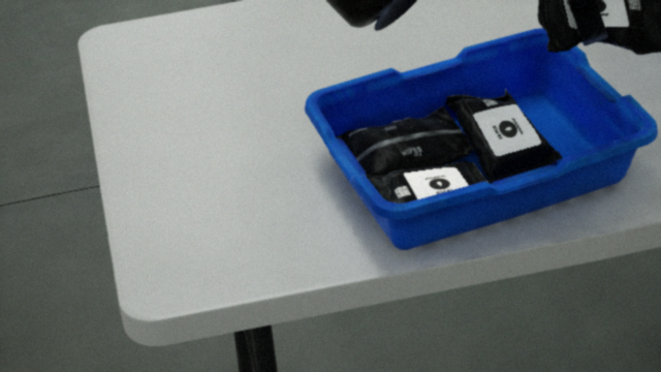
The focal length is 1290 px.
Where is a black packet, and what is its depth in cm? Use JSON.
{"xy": [508, 136], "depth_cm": 141.8}
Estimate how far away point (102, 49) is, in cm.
167.9
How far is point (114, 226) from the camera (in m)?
1.39
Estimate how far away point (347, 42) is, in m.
1.65
